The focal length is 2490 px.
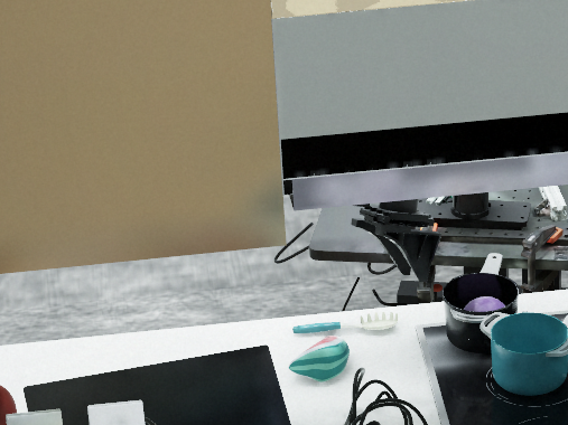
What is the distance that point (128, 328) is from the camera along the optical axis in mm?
5526

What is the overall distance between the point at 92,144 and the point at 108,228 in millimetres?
117

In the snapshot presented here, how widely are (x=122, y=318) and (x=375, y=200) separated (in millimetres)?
2576

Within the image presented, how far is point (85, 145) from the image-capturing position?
9.745 ft

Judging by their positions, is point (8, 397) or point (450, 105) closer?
point (450, 105)

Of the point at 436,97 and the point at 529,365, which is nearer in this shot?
the point at 436,97

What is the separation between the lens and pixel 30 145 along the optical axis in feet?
9.721

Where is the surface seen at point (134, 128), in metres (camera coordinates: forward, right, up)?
(2.965, -0.178, 0.101)

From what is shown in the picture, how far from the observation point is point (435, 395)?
3634 millimetres

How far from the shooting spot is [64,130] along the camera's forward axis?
295.7 cm

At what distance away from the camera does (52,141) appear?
2.963m

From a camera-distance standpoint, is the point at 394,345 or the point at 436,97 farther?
the point at 394,345

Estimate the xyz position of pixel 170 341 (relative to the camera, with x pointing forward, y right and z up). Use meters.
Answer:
(3.813, -0.173, -0.198)

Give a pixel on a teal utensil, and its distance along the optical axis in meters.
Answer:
[328, 326], 3.801 meters

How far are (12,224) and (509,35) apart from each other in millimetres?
639

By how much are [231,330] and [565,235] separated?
66.7cm

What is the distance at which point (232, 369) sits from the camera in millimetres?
3557

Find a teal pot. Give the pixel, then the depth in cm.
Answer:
[523,366], 358.1 cm

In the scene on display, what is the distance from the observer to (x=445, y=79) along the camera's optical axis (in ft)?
9.761
